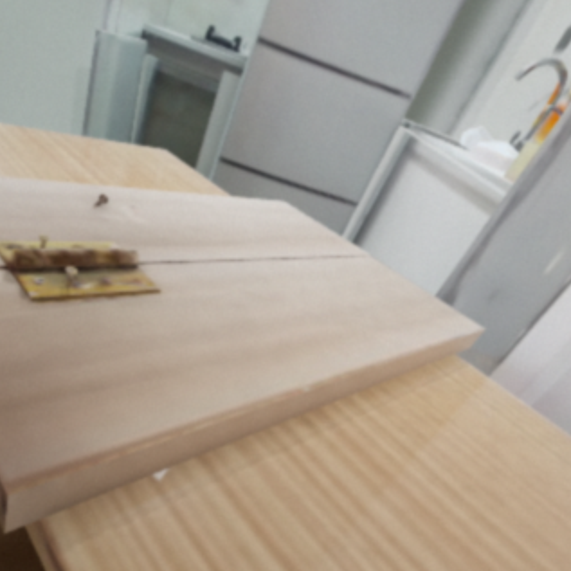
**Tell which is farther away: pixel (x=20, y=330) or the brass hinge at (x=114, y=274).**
brass hinge at (x=114, y=274)

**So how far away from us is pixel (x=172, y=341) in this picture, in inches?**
11.7

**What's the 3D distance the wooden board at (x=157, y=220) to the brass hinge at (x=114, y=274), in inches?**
5.9

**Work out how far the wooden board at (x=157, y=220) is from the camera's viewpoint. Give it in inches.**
18.7

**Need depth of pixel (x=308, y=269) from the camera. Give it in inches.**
20.7

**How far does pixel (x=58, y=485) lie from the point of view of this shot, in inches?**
6.8

